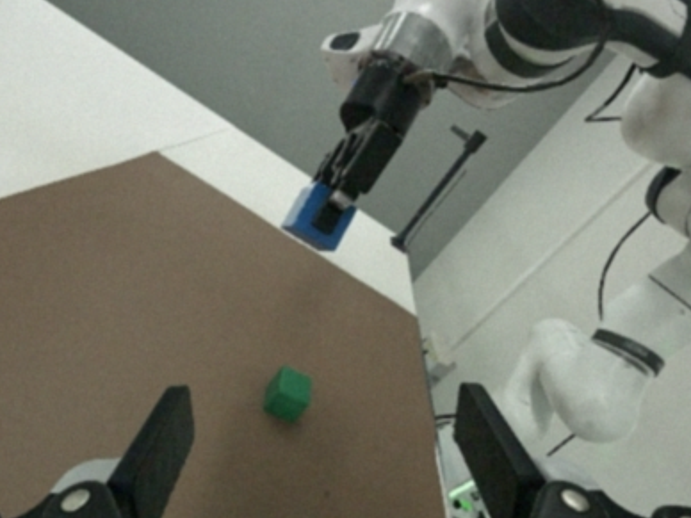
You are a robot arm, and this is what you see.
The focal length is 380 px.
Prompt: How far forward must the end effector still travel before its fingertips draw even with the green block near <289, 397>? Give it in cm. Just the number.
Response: 32.1

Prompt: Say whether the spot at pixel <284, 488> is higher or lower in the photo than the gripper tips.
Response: lower

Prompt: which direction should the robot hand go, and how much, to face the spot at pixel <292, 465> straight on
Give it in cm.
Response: left by 3.9; down by 31.4

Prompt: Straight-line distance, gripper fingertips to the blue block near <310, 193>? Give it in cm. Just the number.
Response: 24.4

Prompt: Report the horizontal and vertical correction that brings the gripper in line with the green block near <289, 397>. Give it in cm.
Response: left by 4.5; down by 24.6

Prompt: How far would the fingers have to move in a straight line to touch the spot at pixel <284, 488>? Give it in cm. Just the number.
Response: 40.1

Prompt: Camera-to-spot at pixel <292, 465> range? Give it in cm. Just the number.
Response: 49.2

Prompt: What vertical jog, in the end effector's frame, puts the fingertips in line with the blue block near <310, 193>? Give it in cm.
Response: up by 3.8

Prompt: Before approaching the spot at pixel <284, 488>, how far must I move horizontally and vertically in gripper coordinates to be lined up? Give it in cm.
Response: left by 4.7; down by 31.6

